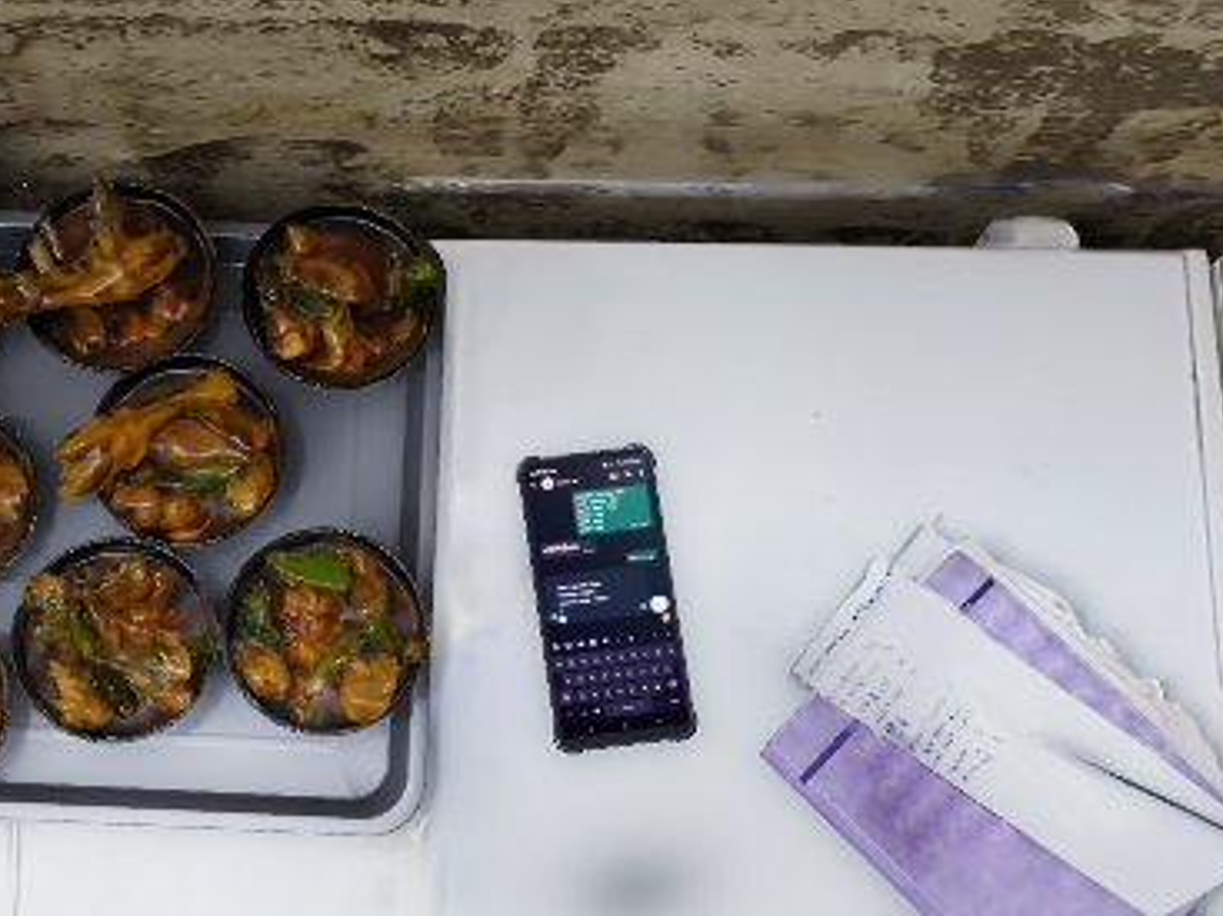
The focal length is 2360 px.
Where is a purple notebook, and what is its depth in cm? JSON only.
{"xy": [941, 837], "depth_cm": 123.0}
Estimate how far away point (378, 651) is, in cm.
123.2
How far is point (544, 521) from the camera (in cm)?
129.0
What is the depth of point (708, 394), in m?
1.325
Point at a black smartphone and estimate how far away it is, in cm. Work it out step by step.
Position in the image: (588, 557)
Opposite edges: (585, 453), (627, 745)
Size in the image = √((627 − 585)² + (745 − 453)²) = 295 px
True size ≈ 16.0 cm
Depth = focal length × true size ÷ size in the image = 2360 × 16.0 ÷ 295 = 128.0 cm
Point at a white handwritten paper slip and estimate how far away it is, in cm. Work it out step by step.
Position in the image: (904, 671)
Opposite edges: (853, 628), (1222, 879)
Size in the image = √((1222 − 853)² + (879 − 628)²) = 446 px
True size ≈ 22.7 cm
Depth = focal length × true size ÷ size in the image = 2360 × 22.7 ÷ 446 = 120.1 cm
